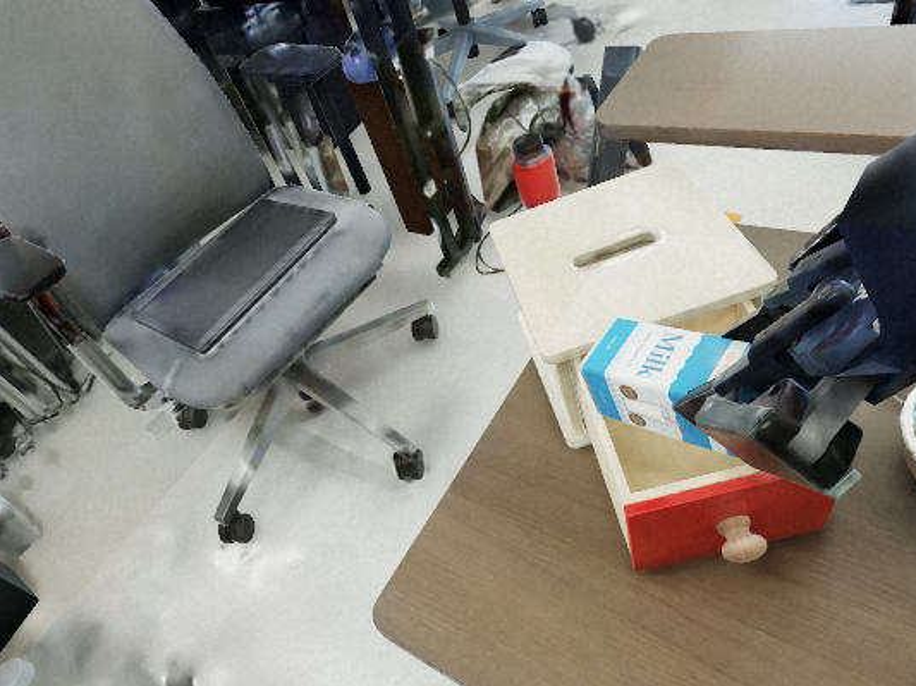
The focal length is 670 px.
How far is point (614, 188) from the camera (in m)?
0.508
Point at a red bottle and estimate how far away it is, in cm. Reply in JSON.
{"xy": [526, 148], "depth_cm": 157.1}
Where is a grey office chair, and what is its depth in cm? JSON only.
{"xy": [71, 95], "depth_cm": 116.8}
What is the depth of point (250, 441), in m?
1.434
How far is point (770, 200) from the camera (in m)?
1.594
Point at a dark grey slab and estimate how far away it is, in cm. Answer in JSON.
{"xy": [277, 232], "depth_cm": 126.0}
